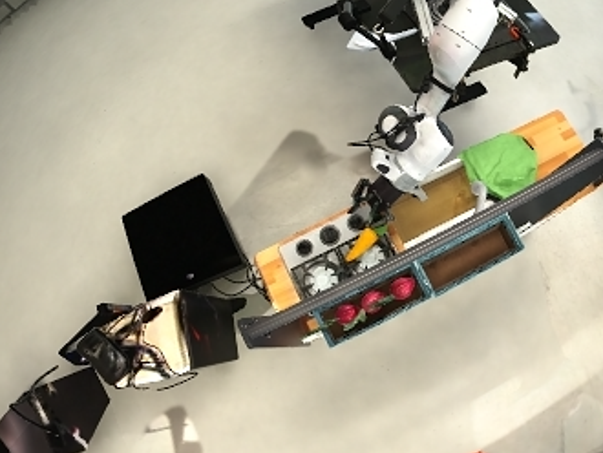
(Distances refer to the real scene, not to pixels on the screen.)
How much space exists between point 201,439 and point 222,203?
1.11 metres

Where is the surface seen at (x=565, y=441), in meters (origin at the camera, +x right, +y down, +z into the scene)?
(1.182, 0.930, 1.245)

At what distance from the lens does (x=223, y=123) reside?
191.5 centimetres

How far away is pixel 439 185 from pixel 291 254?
0.51 metres

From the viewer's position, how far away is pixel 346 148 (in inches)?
69.33

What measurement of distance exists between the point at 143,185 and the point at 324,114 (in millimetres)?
995

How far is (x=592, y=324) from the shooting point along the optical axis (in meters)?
1.36

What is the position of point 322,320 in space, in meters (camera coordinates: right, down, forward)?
(0.049, 0.221, 0.889)

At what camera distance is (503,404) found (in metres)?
1.35

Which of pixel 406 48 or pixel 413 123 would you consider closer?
pixel 413 123

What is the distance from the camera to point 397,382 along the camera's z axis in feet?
4.80

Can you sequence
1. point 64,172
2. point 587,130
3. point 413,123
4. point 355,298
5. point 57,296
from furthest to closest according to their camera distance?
point 64,172 > point 57,296 > point 587,130 > point 355,298 > point 413,123

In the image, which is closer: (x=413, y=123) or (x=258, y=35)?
(x=413, y=123)

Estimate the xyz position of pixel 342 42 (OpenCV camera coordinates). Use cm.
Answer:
(21.8, -99.5, 192.6)

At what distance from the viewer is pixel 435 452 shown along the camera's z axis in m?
1.35

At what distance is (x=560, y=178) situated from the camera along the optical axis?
524 millimetres

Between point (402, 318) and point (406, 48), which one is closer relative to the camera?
point (406, 48)

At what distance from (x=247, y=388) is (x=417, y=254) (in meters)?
1.28

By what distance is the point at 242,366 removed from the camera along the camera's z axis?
1.59 metres

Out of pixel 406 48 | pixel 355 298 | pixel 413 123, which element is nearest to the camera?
pixel 413 123

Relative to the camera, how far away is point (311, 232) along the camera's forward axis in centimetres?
108.0

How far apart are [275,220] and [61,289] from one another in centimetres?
128.8

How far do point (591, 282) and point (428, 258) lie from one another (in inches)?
45.76
